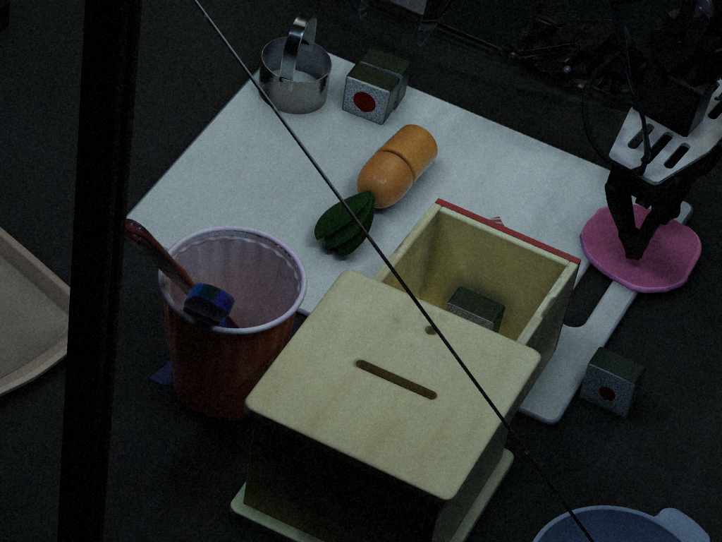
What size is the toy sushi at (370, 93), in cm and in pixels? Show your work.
True span ≈ 4.2 cm
Edges: (344, 84), (394, 102)
Span in the image = √((394 - 344)² + (102 - 84)²) = 53 px
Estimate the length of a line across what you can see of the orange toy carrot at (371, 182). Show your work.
True span ≈ 3.6 cm
Edges: (359, 171), (393, 203)
Span in the image = √((393 - 359)² + (203 - 171)²) = 47 px
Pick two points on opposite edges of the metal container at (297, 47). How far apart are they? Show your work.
True span ≈ 8.2 cm
Edges: (288, 113), (303, 12)
Span in the image = √((303 - 288)² + (113 - 12)²) = 102 px
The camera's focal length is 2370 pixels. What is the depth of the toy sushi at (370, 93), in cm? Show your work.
Distance from the camera = focal length × true span / span in the image = 2370 × 4.2 / 53 = 187.8 cm
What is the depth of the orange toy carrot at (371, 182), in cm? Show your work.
Distance from the camera = focal length × true span / span in the image = 2370 × 3.6 / 47 = 181.5 cm
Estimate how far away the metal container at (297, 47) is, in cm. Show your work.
Distance from the camera = focal length × true span / span in the image = 2370 × 8.2 / 102 = 190.5 cm
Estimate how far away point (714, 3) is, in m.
1.63
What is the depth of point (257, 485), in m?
1.57
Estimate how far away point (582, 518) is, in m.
1.57
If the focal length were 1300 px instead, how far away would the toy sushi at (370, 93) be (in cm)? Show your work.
Distance from the camera = focal length × true span / span in the image = 1300 × 4.2 / 53 = 103.0 cm
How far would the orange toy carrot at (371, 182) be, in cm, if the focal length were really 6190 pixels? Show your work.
Distance from the camera = focal length × true span / span in the image = 6190 × 3.6 / 47 = 474.1 cm
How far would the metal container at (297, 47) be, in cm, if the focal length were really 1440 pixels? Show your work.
Distance from the camera = focal length × true span / span in the image = 1440 × 8.2 / 102 = 115.8 cm
